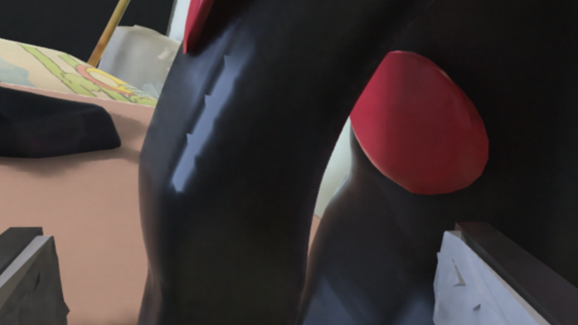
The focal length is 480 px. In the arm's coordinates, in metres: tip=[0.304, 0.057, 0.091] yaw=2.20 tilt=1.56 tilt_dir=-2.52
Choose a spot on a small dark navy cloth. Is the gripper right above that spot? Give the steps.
Small dark navy cloth: at (58, 120)
Going straight down, the gripper lands: below the picture
Offset right in the picture ≈ -0.112 m
Offset up in the picture ≈ 0.262 m
Picture right, in the arm's axes = (cos(yaw), sin(yaw)) = (cos(2.20), sin(2.20)) = (-0.589, 0.808)
Picture up, in the arm's axes = (-sin(yaw), cos(yaw)) = (-0.808, -0.589)
Move = offset right × picture right + offset up × picture up = -0.112 × (-0.589, 0.808) + 0.262 × (-0.808, -0.589) = (-0.146, -0.245) m
Target = tip + move = (0.304, 0.057) + (-0.146, -0.245) = (0.158, -0.188) m
Length of the move = √((-0.146)² + (-0.245)²) = 0.285 m
Lined up (within 0.02 m)? 0.285 ≥ 0.02, so no
